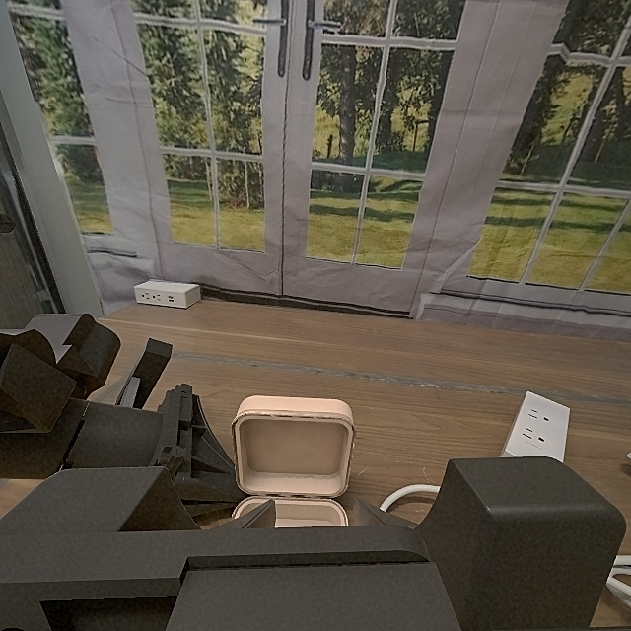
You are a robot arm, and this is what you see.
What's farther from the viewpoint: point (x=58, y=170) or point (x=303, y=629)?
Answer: point (x=58, y=170)
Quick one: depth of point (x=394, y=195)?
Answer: 57 cm
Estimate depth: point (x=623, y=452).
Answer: 35 cm
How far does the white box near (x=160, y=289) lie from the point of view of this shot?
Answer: 67 cm
